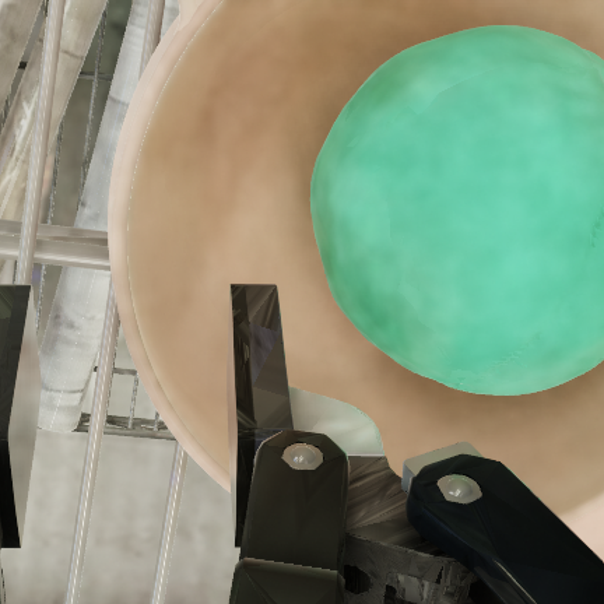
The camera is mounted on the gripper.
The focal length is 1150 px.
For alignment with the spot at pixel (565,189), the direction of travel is right.
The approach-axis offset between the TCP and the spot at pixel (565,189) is 8 millimeters.
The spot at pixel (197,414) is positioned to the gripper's right.
